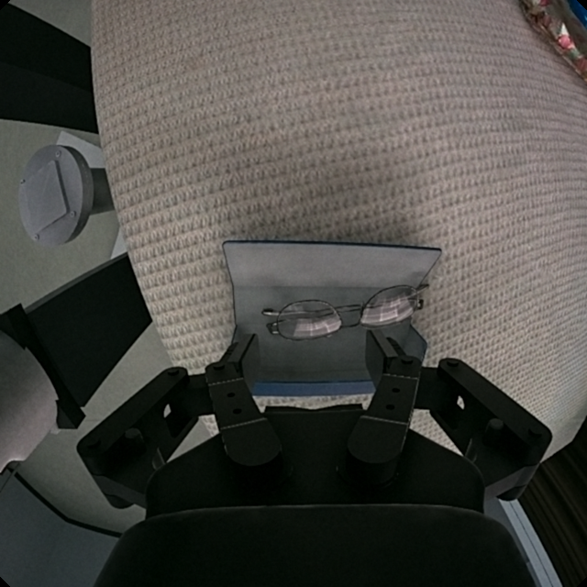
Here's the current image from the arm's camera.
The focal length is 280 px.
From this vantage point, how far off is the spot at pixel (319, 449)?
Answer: 6.3 cm.
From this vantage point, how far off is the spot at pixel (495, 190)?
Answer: 19.7 cm.
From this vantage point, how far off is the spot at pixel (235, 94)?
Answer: 16.8 cm.
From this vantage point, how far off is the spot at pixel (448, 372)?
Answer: 9.1 cm.
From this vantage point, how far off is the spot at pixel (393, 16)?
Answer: 14.0 cm.
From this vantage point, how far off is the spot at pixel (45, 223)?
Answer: 37.8 cm.
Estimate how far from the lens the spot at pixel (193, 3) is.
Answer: 13.1 cm.
